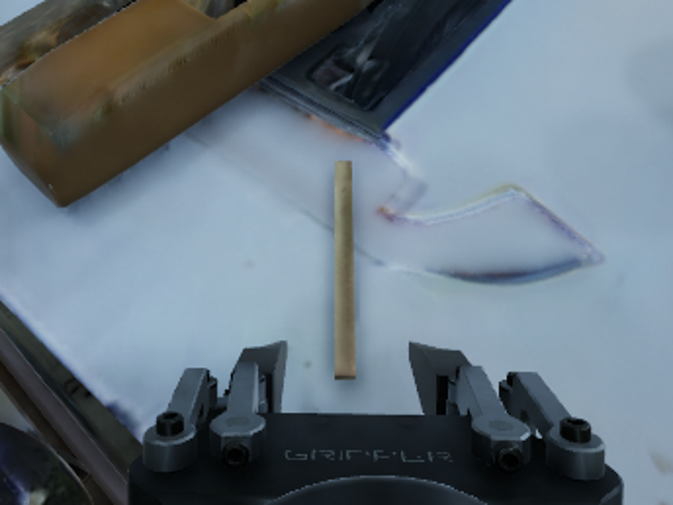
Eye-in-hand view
The brown wooden hand plane near [190, 71] is how far from the camera (inches)? Return JSON.
=> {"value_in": 10.9}
Say which is nearer to the lens: pixel [355, 312] or pixel [556, 118]. Return JSON.
=> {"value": "pixel [355, 312]"}
What's the camera's distance to pixel [77, 337] (inches)? Return JSON.
=> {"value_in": 9.9}
